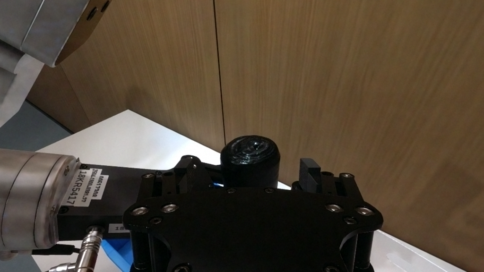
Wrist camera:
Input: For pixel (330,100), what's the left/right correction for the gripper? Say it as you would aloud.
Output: Seventeen centimetres to the right
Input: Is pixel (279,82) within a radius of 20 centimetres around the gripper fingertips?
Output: Nope
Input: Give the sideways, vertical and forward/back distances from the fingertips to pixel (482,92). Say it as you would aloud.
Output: Thirty-three centimetres to the right, then five centimetres up, then seventeen centimetres forward
